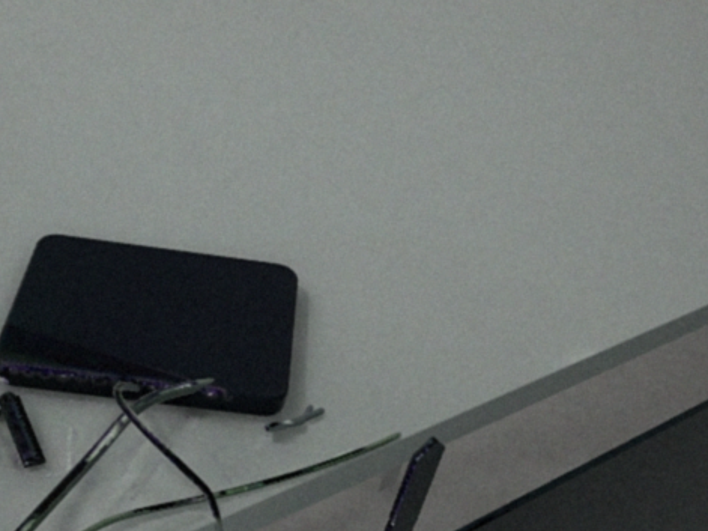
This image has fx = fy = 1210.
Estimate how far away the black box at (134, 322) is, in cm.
70.7
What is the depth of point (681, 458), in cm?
79.3
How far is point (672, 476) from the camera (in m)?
0.80
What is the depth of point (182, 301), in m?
0.73
